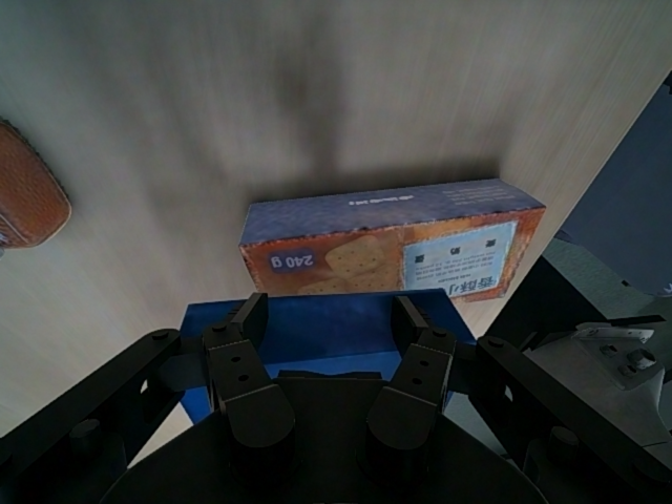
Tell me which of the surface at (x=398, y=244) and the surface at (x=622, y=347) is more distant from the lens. The surface at (x=622, y=347)
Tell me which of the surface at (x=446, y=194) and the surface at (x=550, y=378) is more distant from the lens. The surface at (x=446, y=194)
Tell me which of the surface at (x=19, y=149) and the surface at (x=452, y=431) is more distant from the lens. The surface at (x=19, y=149)
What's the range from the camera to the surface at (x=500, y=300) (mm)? 346 millimetres
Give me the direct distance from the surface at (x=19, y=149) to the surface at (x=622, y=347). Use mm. 693 millimetres
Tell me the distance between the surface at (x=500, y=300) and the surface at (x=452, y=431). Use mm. 332 millimetres
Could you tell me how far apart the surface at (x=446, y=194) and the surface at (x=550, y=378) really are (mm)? 146 millimetres
